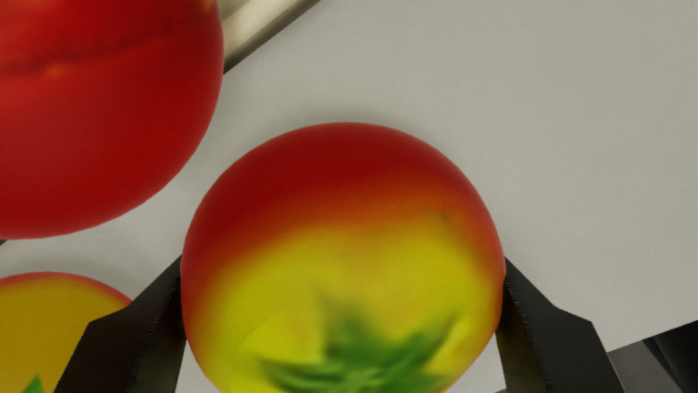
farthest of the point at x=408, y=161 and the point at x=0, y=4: point at x=408, y=161
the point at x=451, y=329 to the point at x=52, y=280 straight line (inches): 4.3
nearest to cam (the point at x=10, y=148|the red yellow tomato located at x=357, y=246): point at x=10, y=148
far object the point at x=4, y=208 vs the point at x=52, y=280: point at x=52, y=280
